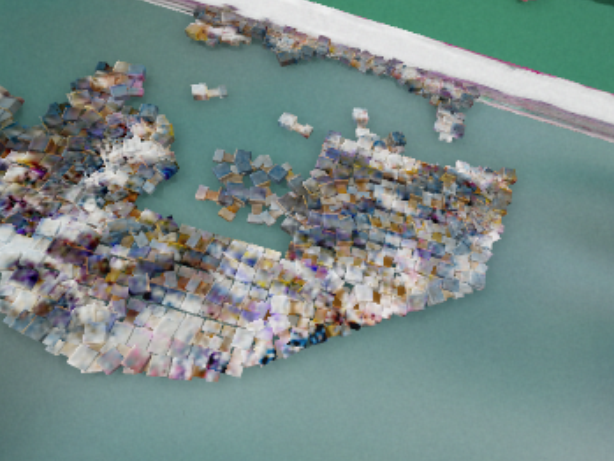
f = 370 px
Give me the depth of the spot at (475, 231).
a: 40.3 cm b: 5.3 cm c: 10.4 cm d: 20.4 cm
d: 20.4 cm
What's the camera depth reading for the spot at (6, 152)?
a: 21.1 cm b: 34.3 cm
a: 21.1 cm
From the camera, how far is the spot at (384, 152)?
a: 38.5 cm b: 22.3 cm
b: 22.3 cm
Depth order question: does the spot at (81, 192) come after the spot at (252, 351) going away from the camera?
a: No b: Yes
b: Yes
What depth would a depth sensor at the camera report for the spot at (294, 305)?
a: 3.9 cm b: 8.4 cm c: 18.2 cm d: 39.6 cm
c: 18.2 cm
